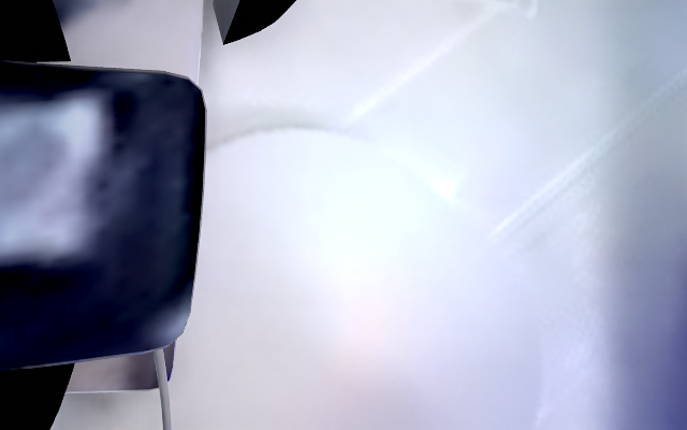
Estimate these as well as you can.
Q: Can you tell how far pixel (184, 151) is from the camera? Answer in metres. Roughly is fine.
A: 0.16 metres, roughly.
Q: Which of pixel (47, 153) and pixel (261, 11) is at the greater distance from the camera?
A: Looks like pixel (261, 11).
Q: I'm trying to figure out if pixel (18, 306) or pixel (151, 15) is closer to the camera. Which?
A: The closer one is pixel (18, 306).
